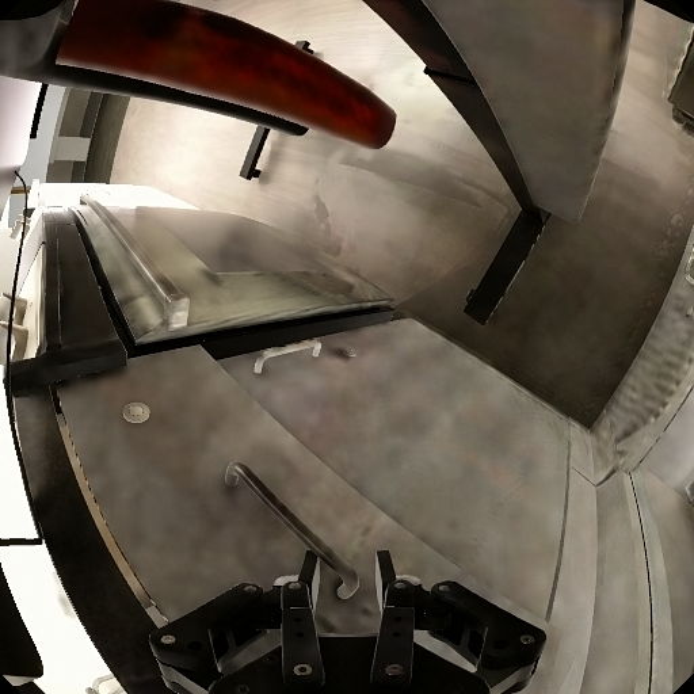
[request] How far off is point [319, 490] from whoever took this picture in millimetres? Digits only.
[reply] 222
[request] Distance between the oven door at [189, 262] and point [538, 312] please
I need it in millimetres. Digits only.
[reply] 735
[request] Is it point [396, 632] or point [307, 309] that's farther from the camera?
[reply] point [307, 309]
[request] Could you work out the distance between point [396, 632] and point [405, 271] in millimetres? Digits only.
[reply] 868
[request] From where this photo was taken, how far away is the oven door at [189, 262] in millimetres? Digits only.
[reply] 428
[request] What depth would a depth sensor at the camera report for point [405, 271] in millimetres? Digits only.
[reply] 880
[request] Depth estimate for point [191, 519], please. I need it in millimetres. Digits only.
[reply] 164
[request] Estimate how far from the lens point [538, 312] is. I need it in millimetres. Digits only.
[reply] 688
